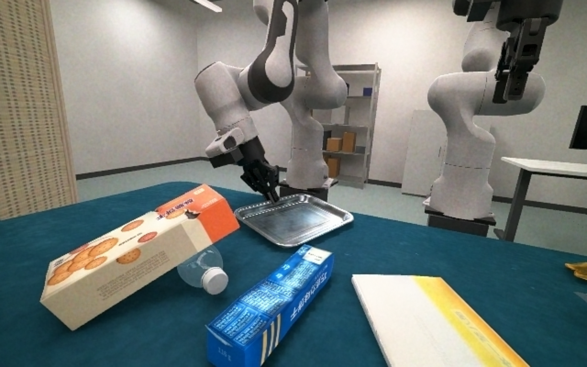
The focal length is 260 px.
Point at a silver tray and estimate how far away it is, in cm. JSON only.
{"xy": [299, 212], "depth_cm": 67.6}
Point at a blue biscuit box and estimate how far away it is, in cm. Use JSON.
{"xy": [232, 336], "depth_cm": 24.8}
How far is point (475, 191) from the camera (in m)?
0.714
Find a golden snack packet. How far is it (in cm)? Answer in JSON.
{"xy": [581, 268], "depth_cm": 47.3}
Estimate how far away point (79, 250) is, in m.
0.345
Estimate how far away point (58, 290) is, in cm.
28.1
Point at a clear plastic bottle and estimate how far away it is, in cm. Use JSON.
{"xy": [204, 258], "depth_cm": 36.1}
